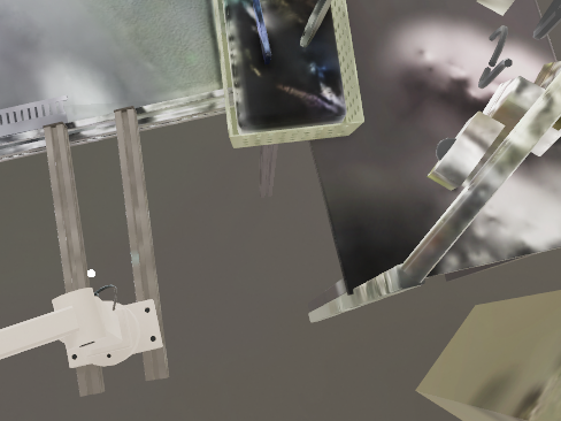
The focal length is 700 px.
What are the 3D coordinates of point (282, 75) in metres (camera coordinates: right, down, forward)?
(0.002, -0.196, 1.013)

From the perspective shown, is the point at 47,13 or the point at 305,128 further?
the point at 47,13

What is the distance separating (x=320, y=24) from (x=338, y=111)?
0.13m

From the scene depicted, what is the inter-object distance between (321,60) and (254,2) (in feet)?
0.42

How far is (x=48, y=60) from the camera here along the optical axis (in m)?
1.07

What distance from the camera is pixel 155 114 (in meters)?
1.06

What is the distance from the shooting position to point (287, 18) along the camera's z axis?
3.380ft

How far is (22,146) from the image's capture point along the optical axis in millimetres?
1033

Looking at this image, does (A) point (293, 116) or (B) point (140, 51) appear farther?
(B) point (140, 51)

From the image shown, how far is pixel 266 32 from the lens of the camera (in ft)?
3.29

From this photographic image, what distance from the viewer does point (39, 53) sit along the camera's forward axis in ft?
3.51

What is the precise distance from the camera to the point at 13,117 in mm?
1042

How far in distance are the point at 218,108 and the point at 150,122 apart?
0.11 meters

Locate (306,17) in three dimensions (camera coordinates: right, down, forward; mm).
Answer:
(38, -284, 1032)

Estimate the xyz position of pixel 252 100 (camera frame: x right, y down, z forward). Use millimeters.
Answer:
(-41, -158, 1003)

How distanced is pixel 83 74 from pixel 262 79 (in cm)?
28.8

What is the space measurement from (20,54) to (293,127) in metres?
0.45

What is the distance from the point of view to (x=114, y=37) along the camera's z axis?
108.0cm

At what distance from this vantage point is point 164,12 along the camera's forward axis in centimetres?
109.1

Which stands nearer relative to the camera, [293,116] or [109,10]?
[293,116]

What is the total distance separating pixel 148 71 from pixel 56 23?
0.17 meters
